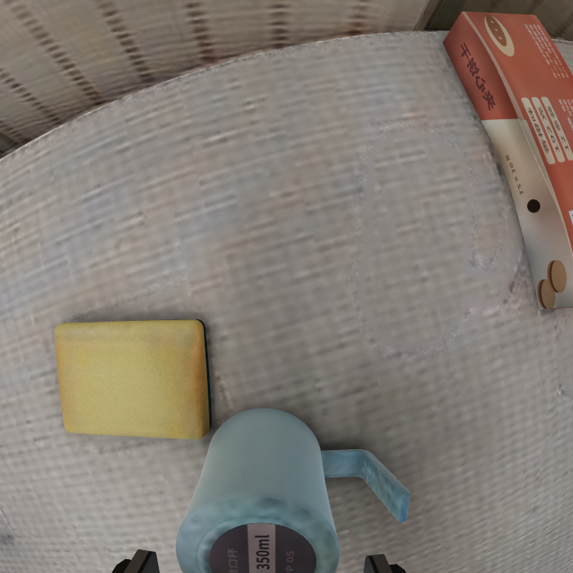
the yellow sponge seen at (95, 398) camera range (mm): 194
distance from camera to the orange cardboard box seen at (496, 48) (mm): 196
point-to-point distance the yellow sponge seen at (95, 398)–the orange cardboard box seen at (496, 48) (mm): 359
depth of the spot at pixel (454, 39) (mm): 224
